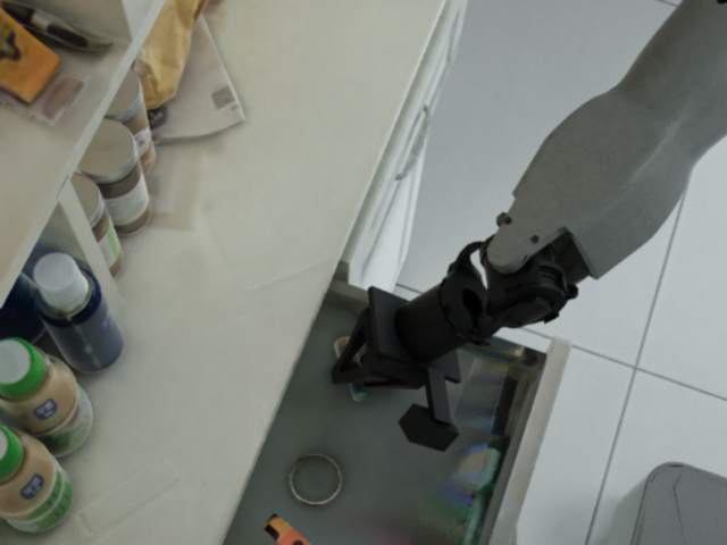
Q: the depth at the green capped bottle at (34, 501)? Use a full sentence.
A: From the viewpoint of this photo, the green capped bottle at (34, 501) is 0.859 metres away.
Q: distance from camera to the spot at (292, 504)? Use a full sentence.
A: The spot at (292, 504) appears at a camera distance of 1.023 metres.
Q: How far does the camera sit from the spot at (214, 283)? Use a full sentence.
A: The scene depth at the spot at (214, 283) is 1.035 metres.
